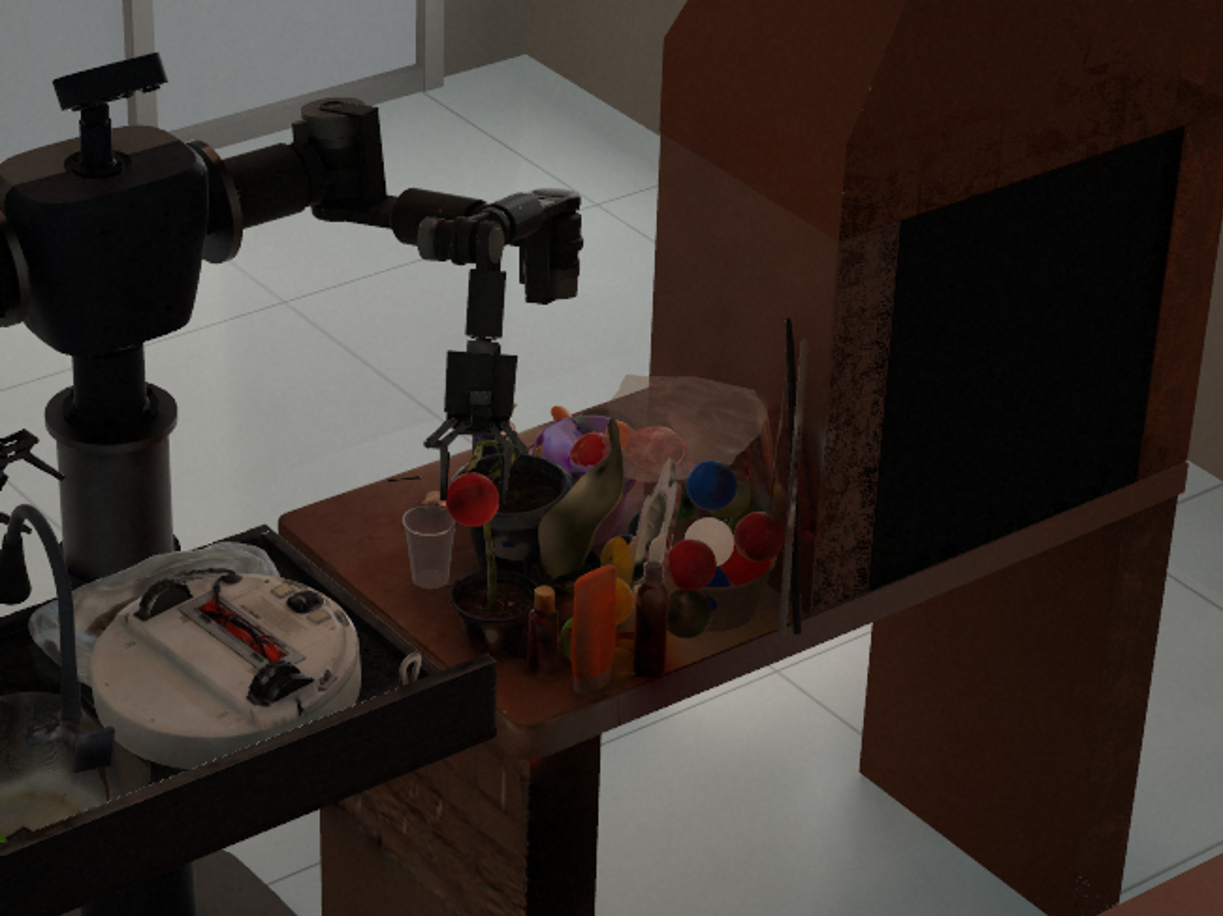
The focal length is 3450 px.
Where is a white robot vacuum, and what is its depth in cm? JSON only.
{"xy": [179, 664], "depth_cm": 448.1}
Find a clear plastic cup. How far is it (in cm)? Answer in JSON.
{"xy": [429, 523], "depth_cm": 484.9}
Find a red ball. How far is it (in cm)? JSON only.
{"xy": [471, 493], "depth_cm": 445.4}
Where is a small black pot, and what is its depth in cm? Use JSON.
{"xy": [492, 591], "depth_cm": 470.7}
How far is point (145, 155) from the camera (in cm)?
471.1
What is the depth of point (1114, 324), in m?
4.97
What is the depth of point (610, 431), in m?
4.73
